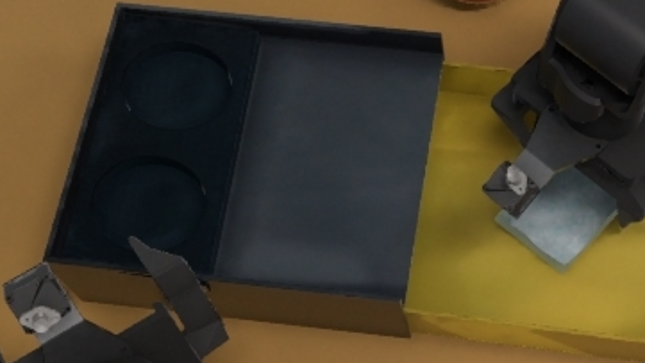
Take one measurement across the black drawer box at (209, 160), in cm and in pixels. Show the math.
True size ≈ 24.6 cm
Edges: (75, 145), (423, 185)
Apparent size = √((423 - 75)² + (185 - 145)²) = 350 px
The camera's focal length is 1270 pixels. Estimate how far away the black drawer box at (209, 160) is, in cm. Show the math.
Distance = focal length · true size / apparent size = 1270 · 24.6 / 350 = 89.3 cm
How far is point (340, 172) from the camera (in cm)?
89.0
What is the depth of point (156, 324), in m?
0.71
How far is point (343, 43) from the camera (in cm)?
93.5
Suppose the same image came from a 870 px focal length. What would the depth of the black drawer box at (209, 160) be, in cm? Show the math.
Distance = focal length · true size / apparent size = 870 · 24.6 / 350 = 61.1 cm
